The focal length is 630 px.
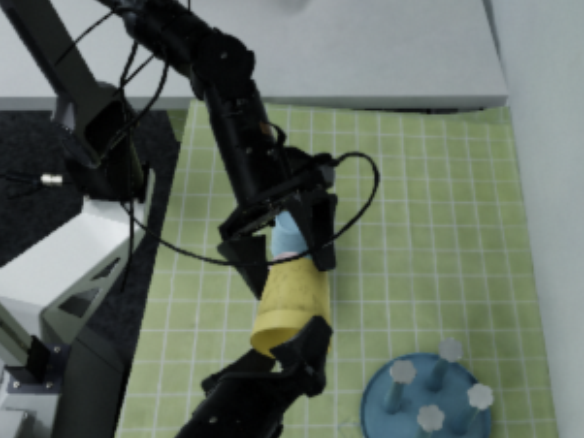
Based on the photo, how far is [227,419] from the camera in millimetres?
489

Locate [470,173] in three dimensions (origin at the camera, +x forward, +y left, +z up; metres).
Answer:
(1.082, -0.316, 0.079)

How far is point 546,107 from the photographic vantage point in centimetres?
96.8

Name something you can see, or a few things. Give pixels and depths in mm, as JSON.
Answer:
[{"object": "blue cup stand", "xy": [449, 433], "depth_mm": 825}]

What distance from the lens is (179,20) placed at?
66.3 centimetres

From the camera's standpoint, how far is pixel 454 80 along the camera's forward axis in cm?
120.7

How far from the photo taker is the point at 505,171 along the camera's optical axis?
1081 mm

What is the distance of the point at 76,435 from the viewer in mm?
1196

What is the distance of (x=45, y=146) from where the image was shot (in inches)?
83.03

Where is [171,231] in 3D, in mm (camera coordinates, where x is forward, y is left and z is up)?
(1028, 176, -24)

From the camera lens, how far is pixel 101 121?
924 millimetres
